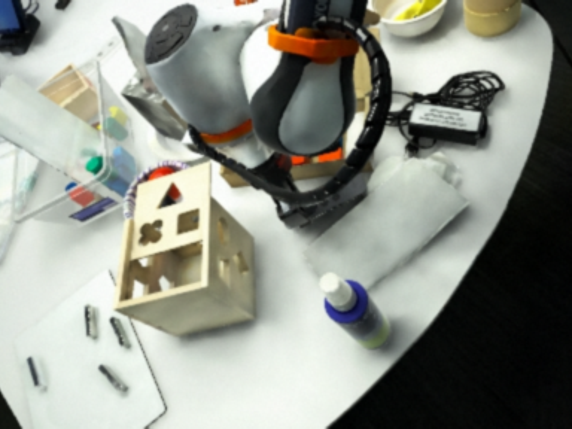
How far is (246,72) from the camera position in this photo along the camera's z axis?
442 mm

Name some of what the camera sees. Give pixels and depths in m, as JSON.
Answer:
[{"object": "black power adapter", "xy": [462, 127], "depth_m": 0.672}, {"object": "wooden shape sorter cube", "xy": [215, 295], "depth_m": 0.607}, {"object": "spray bottle", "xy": [368, 321], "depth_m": 0.515}]

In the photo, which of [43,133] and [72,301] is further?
[43,133]

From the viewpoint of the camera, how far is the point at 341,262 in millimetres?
670

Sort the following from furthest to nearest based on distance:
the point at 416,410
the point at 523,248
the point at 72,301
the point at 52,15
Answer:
the point at 52,15 → the point at 523,248 → the point at 416,410 → the point at 72,301

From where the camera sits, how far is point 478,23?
2.484 ft

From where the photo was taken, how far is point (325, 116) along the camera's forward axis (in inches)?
15.91

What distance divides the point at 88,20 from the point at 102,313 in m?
0.93

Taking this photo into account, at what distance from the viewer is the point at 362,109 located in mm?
785

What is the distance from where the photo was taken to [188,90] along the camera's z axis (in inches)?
17.88

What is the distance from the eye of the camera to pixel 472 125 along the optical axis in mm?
669

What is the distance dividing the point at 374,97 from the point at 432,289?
38.4cm

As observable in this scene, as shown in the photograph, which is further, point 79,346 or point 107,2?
point 107,2

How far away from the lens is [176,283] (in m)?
0.76

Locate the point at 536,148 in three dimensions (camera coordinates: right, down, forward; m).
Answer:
(0.836, -0.221, 1.465)

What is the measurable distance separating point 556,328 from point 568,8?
0.85 m

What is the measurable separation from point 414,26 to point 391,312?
511 mm

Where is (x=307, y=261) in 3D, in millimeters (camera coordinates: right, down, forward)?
(34, 71, 694)
